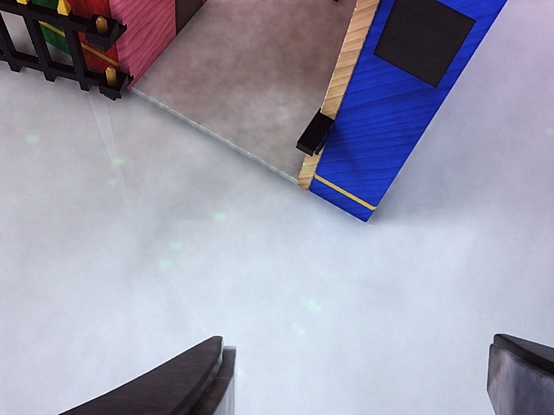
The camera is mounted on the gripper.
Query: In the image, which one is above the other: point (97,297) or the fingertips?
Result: Point (97,297).
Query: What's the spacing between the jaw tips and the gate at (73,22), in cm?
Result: 20 cm.
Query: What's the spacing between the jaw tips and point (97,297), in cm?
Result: 18 cm.
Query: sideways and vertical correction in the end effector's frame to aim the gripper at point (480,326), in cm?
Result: Right 7 cm / down 6 cm.
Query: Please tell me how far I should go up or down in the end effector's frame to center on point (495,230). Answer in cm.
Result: Down 2 cm.
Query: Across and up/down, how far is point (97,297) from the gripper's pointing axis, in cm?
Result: Left 8 cm / down 4 cm.
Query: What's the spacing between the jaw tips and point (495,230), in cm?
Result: 22 cm.
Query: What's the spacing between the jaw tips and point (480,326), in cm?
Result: 19 cm.
